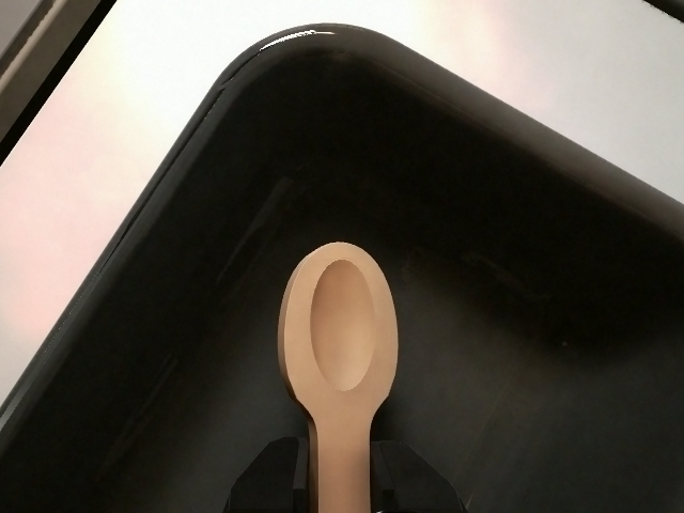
Of the wooden spoon @ [324, 353] and the surface at [92, 4], the shallower in depth is the wooden spoon @ [324, 353].
Of the surface at [534, 5] and the surface at [355, 164], the shallower in depth is the surface at [534, 5].
Of the surface at [0, 114] and the surface at [188, 319], the shallower in depth is the surface at [188, 319].
Of the surface at [91, 304] and the surface at [485, 48], the shallower in depth is the surface at [91, 304].
